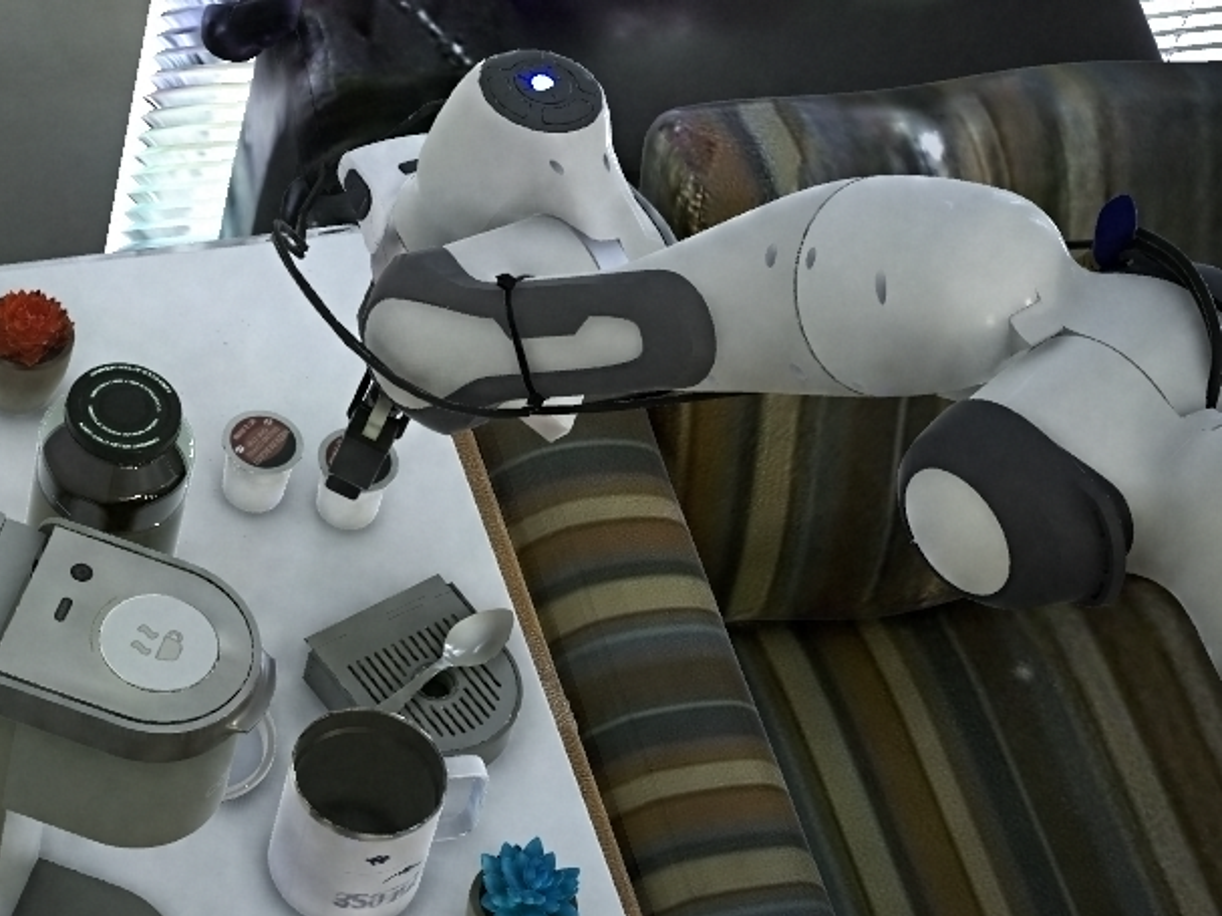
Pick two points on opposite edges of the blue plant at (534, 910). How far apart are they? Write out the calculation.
Actual span ~ 6.3 cm
Opposite edges: (465, 910), (577, 910)
Span in pixels = 577 - 465 = 112 px
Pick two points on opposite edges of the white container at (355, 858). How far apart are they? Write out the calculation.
Actual span ~ 9.2 cm
Opposite edges: (286, 782), (428, 853)
Span in pixels = sqrt((428 - 286)**2 + (853 - 782)**2) = 159 px
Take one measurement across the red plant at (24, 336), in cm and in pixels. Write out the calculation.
Actual span ~ 7.9 cm
Opposite edges: (24, 289), (24, 414)
Span in pixels = 414 - 289 = 125 px
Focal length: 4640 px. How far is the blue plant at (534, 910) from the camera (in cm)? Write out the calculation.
Depth = focal length * actual span / span in pixels = 4640 * 6.3 / 112 = 261.0 cm
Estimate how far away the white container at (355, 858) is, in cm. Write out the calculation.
Depth = focal length * actual span / span in pixels = 4640 * 9.2 / 159 = 268.5 cm
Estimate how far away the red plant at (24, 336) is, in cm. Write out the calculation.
Depth = focal length * actual span / span in pixels = 4640 * 7.9 / 125 = 293.2 cm
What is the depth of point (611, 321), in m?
2.349
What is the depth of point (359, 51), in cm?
333.6
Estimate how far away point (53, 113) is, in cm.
339.6
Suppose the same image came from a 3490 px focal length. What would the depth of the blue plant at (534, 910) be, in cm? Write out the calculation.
Depth = focal length * actual span / span in pixels = 3490 * 6.3 / 112 = 196.3 cm
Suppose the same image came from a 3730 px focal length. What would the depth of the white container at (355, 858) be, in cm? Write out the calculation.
Depth = focal length * actual span / span in pixels = 3730 * 9.2 / 159 = 215.8 cm
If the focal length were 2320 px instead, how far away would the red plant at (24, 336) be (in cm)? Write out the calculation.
Depth = focal length * actual span / span in pixels = 2320 * 7.9 / 125 = 146.6 cm
